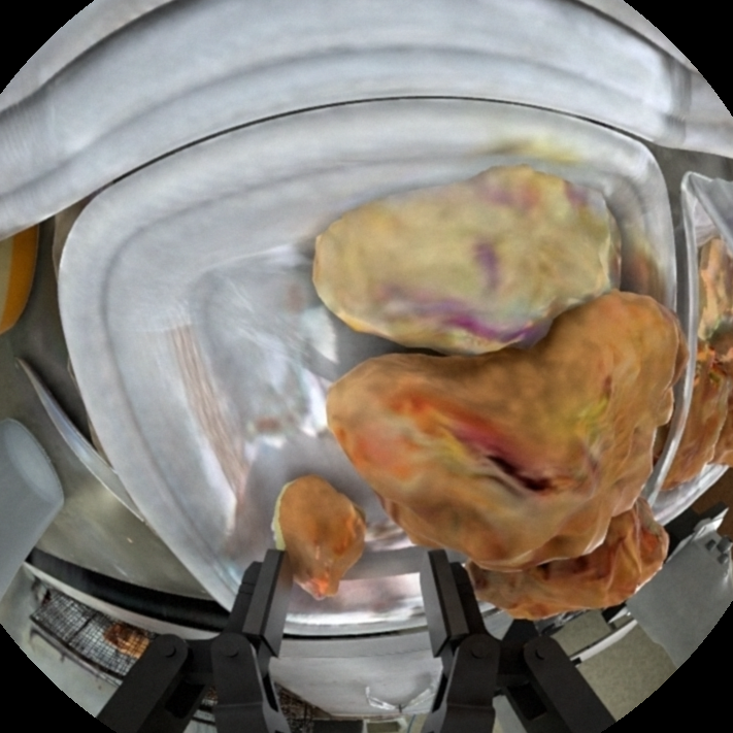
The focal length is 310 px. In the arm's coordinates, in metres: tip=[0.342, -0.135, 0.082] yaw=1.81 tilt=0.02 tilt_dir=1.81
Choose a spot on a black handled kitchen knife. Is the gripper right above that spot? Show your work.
Black handled kitchen knife: at (96, 462)
Going straight down, the gripper lands at: (355, 549)
Error right in the image ~ -0.134 m
Error up in the image ~ 0.018 m
Image right, in the arm's axes = (cos(yaw), sin(yaw)) = (cos(1.81), sin(1.81)) = (-0.237, 0.972)
Image up, in the arm's axes = (-sin(yaw), cos(yaw)) = (-0.972, -0.237)
Move = error right * image right + error up * image up = -0.134 * (-0.237, 0.972) + 0.018 * (-0.972, -0.237) = (0.014, -0.135) m
Target = tip + move = (0.342, -0.135) + (0.014, -0.135) = (0.356, -0.270) m
Length of the move = sqrt(0.014**2 + (-0.135)**2) = 0.136 m
Lined up (within 0.02 m)? 0.136 >= 0.02, so no
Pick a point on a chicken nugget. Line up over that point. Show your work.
Chicken nugget: at (312, 531)
Going straight down, the gripper lands at: (355, 549)
Error right in the image ~ -0.014 m
Error up in the image ~ 0.018 m
Image right, in the arm's axes = (cos(yaw), sin(yaw)) = (cos(1.81), sin(1.81)) = (-0.237, 0.972)
Image up, in the arm's axes = (-sin(yaw), cos(yaw)) = (-0.972, -0.237)
Move = error right * image right + error up * image up = -0.014 * (-0.237, 0.972) + 0.018 * (-0.972, -0.237) = (-0.014, -0.018) m
Target = tip + move = (0.342, -0.135) + (-0.014, -0.018) = (0.328, -0.153) m
Length of the move = sqrt((-0.014)**2 + (-0.018)**2) = 0.023 m
Lined up before moving (within 0.02 m)? 0.023 >= 0.02, so no
